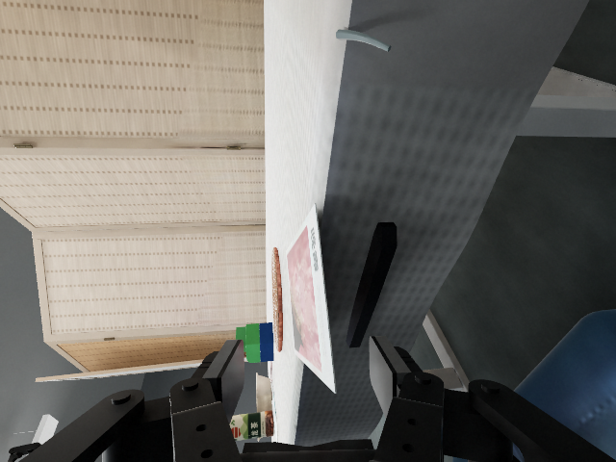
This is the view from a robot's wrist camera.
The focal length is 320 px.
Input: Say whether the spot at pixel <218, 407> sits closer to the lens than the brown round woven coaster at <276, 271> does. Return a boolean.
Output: True
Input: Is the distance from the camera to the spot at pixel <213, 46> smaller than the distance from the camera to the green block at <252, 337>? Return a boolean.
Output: False
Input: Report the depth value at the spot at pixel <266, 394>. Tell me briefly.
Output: About 0.99m.
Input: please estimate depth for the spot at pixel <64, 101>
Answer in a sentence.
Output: The depth is 0.97m.
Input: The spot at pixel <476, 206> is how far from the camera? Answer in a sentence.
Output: I'd say 0.20m.
